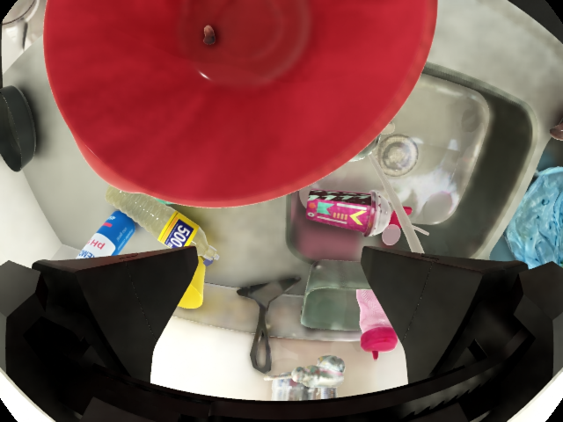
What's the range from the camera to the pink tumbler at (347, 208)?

roughly 40.4 cm

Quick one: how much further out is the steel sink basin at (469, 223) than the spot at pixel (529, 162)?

roughly 16.7 cm

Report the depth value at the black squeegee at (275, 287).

roughly 43.2 cm

